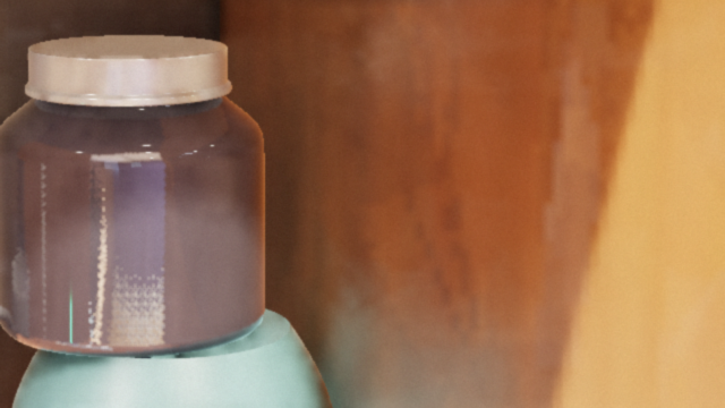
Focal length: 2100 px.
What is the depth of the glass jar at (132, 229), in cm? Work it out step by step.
Physical size ≈ 9.5 cm
Opposite edges: (132, 35), (132, 357)
Size in pixels = 357 - 35 = 322 px
Depth = focal length · physical size / size in pixels = 2100 · 9.5 / 322 = 62.0 cm
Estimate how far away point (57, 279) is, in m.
0.583
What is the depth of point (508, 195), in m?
0.497
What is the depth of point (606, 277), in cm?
44.8
